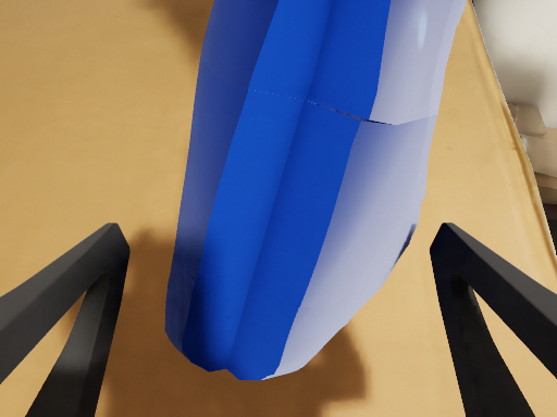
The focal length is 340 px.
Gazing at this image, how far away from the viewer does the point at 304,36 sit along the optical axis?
0.224 feet

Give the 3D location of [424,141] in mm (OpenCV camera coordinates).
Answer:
(44, -20, 103)

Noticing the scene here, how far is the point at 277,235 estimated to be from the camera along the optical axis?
3.51 inches

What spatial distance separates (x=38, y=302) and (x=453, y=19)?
12.7 centimetres

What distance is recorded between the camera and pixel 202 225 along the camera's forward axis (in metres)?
0.081

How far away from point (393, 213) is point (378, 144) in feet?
0.102

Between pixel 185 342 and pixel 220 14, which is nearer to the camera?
pixel 220 14

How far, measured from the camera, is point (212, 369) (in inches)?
4.39

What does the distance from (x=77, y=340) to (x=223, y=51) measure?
8.5 centimetres

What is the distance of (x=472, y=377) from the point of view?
0.297 ft

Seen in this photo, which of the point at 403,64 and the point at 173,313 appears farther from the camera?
the point at 173,313

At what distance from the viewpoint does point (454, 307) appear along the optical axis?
3.86 inches

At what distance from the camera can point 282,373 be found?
102 millimetres

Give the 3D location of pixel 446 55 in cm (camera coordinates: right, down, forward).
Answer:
(5.1, -4.6, 10.3)

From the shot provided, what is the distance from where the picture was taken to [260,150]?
7.7cm

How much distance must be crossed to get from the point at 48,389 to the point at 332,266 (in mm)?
80

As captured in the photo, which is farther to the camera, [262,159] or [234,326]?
[234,326]
